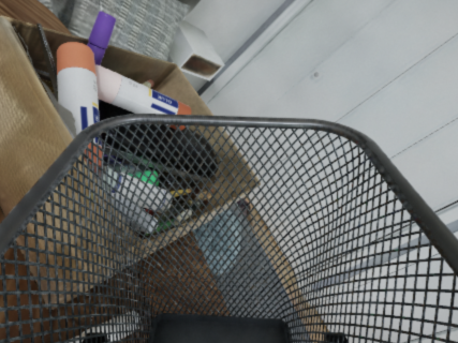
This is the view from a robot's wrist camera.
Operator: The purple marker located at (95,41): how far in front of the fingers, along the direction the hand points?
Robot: Approximately 19.1 cm.
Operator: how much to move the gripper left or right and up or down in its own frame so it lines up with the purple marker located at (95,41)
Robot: You'd move 11.0 cm to the left and 13.4 cm up.
